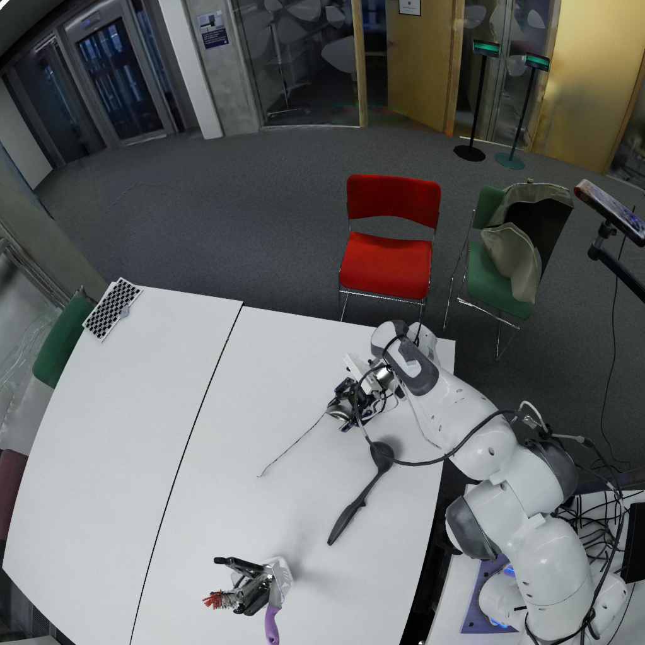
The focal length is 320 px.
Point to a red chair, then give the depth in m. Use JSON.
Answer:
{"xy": [401, 263], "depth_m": 1.553}

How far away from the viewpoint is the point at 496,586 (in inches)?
20.56

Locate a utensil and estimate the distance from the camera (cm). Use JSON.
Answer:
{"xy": [233, 598], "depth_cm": 48.4}

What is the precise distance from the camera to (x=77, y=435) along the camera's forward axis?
927mm

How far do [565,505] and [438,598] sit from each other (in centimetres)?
83.9

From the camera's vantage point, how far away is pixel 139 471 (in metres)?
0.854

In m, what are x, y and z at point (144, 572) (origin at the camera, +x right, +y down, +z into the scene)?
(-0.544, 0.764, 0.673)

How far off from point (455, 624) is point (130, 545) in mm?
973

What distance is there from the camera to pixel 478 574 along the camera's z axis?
0.592 meters

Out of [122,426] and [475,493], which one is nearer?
[475,493]

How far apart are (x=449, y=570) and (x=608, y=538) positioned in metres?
0.543

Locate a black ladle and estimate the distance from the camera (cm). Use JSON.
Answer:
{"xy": [385, 464], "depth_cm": 80.4}

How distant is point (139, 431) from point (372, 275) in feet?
3.942

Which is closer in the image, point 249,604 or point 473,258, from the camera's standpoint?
point 249,604

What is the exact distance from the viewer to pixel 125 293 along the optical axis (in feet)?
4.132

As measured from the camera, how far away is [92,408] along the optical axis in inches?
38.78

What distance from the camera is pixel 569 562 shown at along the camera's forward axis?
24.0 cm

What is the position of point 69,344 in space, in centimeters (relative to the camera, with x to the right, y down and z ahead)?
(-127.4, 11.2, 128.6)

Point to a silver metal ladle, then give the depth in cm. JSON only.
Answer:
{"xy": [340, 414], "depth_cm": 82.4}

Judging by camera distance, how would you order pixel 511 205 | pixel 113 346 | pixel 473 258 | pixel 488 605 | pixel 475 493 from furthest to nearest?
1. pixel 473 258
2. pixel 511 205
3. pixel 113 346
4. pixel 488 605
5. pixel 475 493

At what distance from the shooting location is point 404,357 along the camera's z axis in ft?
1.912
